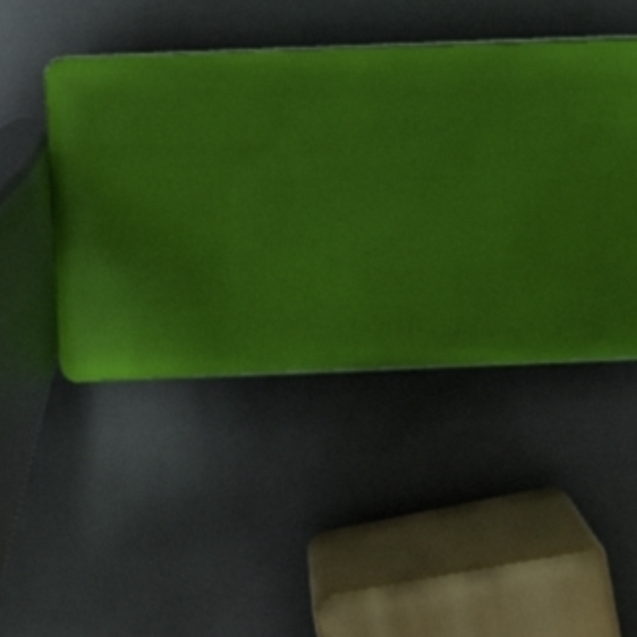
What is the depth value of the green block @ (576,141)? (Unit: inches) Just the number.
3.9

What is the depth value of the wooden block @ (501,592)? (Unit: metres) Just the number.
0.109

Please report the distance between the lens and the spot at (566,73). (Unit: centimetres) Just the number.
9.8

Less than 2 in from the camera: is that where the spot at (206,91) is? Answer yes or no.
No

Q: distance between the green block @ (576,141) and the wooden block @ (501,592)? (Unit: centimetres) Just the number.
4.0

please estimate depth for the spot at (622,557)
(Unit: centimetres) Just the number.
12.6

